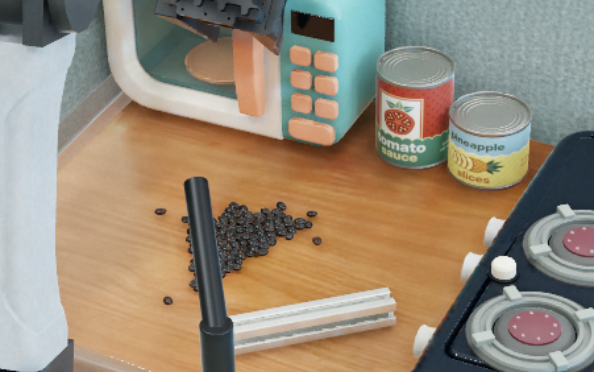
**Find the distance between the dark toy stove at (560, 275) and the camera. (in meters) Format: JSON**
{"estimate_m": 1.28}

**From the camera's point of view, is the white grooved rail at (293, 325) more than 0.56 metres away? Format: JSON**
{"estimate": true}

**what is distance of point (513, 190) to the camera
(in meters) Format: JSON**
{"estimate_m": 1.48}

**Tell me how far into the scene point (152, 243) sits, measured from the camera. (in meters) Format: JSON**
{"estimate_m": 1.43}

**Please tell me the depth of point (268, 325) as seen from the camera. (in meters) Format: JSON**
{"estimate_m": 1.31}

